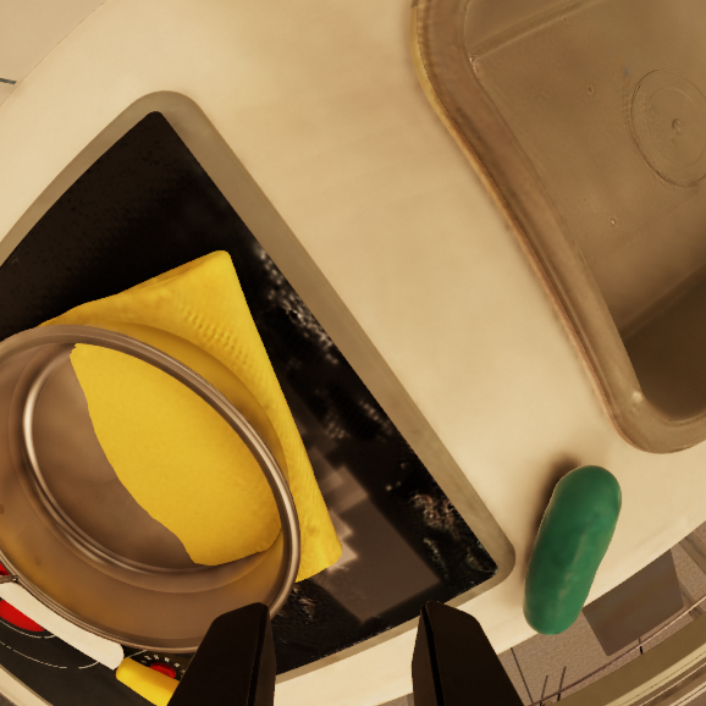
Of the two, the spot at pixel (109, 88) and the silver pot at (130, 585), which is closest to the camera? The spot at pixel (109, 88).
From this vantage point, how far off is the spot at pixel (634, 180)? 17cm.
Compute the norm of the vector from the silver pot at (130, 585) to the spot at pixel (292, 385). 9cm.
